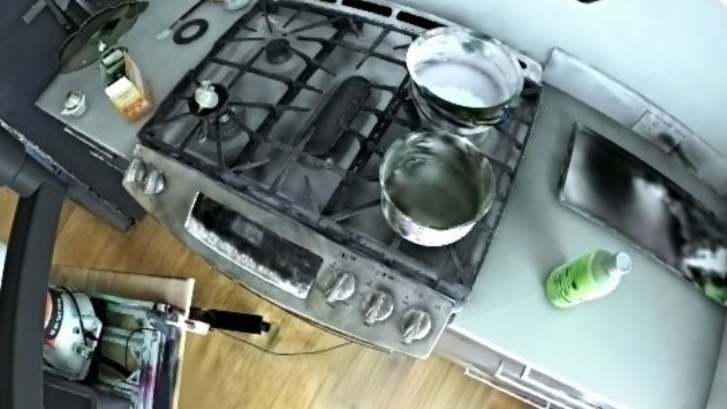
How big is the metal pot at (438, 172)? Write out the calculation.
True size ≈ 18.4 cm
Edge pixels: (392, 227), (459, 136)
Size in the image = √((459 − 392)² + (227 − 136)²) = 113 px
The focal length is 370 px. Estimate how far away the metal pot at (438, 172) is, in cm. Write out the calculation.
Depth = focal length × true size / size in the image = 370 × 18.4 / 113 = 60.2 cm
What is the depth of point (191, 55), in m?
0.857
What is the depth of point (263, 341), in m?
1.491
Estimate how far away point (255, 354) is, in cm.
147.5
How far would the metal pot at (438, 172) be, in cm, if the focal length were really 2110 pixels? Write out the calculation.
Depth = focal length × true size / size in the image = 2110 × 18.4 / 113 = 343.6 cm
